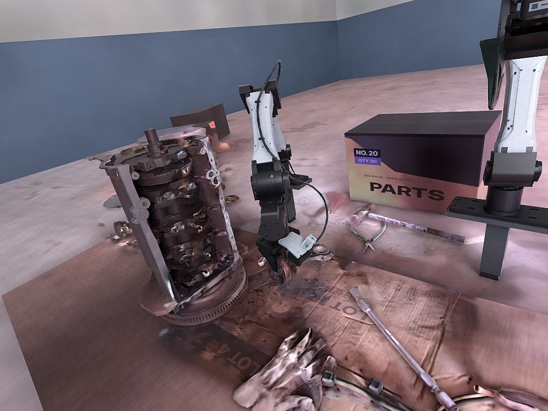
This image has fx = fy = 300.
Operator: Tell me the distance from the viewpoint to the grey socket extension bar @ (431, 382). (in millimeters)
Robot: The grey socket extension bar @ (431, 382) sits about 516 mm away.
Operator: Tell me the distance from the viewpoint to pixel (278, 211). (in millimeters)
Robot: Pixel (278, 211) sits about 657 mm away.
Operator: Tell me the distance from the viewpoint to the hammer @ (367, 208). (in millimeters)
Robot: The hammer @ (367, 208) sits about 1103 mm away.
